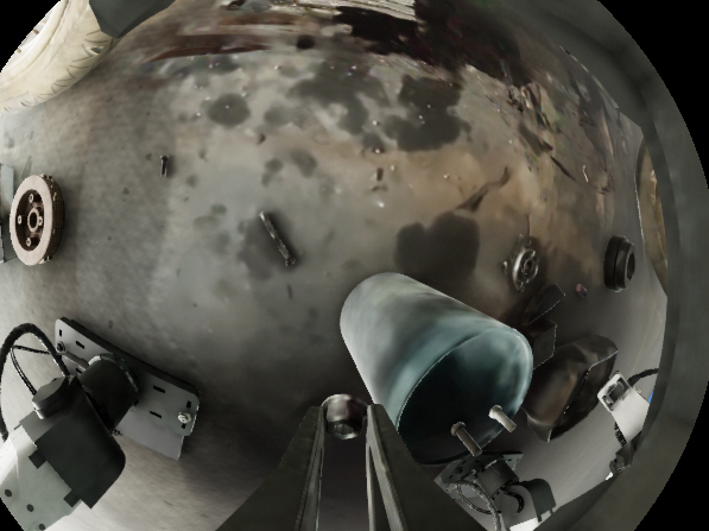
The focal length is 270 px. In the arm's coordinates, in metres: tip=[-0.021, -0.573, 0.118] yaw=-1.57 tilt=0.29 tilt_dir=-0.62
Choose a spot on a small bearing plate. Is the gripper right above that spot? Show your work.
Small bearing plate: pixel (513, 266)
Where the gripper would land: (310, 298)
Offset right in the image ≈ 0.240 m
Offset up in the image ≈ 0.030 m
Image right, in the arm's axes = (cos(yaw), sin(yaw)) = (cos(-1.57), sin(-1.57)) = (0.001, -1.000)
Image up, in the arm's axes = (-sin(yaw), cos(yaw)) = (1.000, 0.001)
Move = offset right × image right + offset up × image up = 0.240 × (0.001, -1.000) + 0.030 × (1.000, 0.001) = (0.030, -0.240) m
Target = tip + move = (-0.021, -0.573) + (0.030, -0.240) = (0.009, -0.813) m
Distance to move = √(0.030² + (-0.240)²) = 0.242 m
Lined up (within 0.02 m)? 0.242 ≥ 0.02, so no
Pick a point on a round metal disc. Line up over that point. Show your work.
Round metal disc: pixel (39, 201)
Where the gripper would land: (310, 298)
Offset right in the image ≈ -0.324 m
Offset up in the image ≈ 0.126 m
Image right, in the arm's axes = (cos(yaw), sin(yaw)) = (cos(-1.57), sin(-1.57)) = (0.001, -1.000)
Image up, in the arm's axes = (-sin(yaw), cos(yaw)) = (1.000, 0.001)
Move = offset right × image right + offset up × image up = -0.324 × (0.001, -1.000) + 0.126 × (1.000, 0.001) = (0.126, 0.324) m
Target = tip + move = (-0.021, -0.573) + (0.126, 0.324) = (0.105, -0.249) m
Distance to move = √(0.126² + 0.324²) = 0.348 m
Lined up before moving (within 0.02 m)? 0.348 ≥ 0.02, so no
